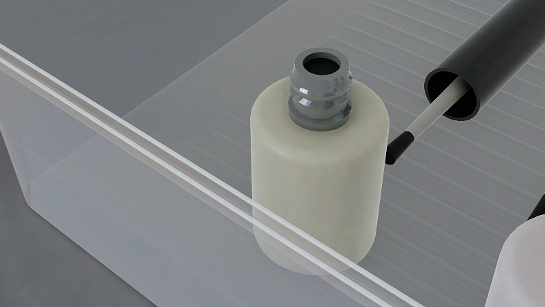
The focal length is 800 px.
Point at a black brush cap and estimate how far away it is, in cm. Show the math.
Position in the image: (494, 64)
Edges: (446, 56), (490, 100)
Span in pixels = sqrt((490 - 446)**2 + (100 - 56)**2) = 62 px
True span ~ 1.6 cm
Distance from the camera = focal length * true span / span in pixels = 800 * 1.6 / 62 = 20.6 cm
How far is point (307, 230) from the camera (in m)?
0.172
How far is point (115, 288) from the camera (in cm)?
18.6
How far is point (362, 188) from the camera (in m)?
0.166
